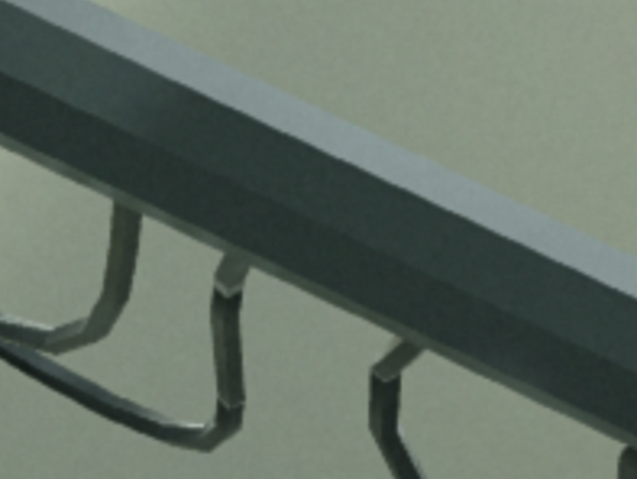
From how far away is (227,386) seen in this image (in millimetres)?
449

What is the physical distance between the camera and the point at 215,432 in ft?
1.535

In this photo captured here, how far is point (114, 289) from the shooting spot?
1.460 feet

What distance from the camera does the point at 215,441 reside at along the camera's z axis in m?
0.471

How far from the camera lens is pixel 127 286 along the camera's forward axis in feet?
1.462

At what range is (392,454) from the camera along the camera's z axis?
42.6 cm

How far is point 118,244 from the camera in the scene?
43.0cm
